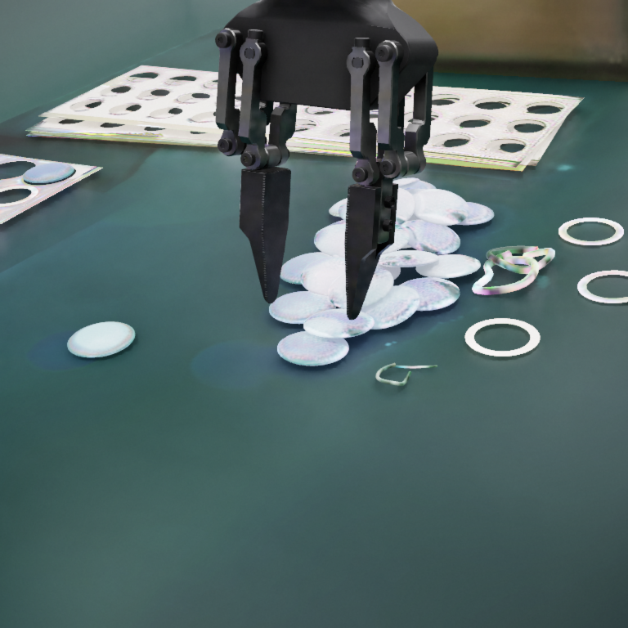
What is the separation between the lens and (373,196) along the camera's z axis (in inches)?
19.60

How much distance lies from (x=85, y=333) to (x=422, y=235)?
0.18 meters

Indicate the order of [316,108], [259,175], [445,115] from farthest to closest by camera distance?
[316,108]
[445,115]
[259,175]

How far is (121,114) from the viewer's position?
842mm

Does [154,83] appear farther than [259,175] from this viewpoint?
Yes

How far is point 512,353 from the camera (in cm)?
52.6

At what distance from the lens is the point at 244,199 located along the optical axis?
0.53m

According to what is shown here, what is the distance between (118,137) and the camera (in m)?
0.81

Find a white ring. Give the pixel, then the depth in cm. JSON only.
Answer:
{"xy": [468, 337], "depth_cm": 54.1}

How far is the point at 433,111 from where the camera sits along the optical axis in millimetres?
789

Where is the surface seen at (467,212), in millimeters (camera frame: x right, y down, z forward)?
(81, -54, 641)

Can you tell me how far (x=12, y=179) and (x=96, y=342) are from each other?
0.24 m

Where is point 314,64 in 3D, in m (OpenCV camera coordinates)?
(0.000, -0.103, 0.498)

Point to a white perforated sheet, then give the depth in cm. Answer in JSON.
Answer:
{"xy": [468, 97], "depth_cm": 80.7}

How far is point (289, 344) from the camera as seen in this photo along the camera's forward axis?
21.33 inches

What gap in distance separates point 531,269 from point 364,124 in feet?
0.45

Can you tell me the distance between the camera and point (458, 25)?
86.2 centimetres

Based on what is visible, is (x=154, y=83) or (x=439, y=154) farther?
(x=154, y=83)
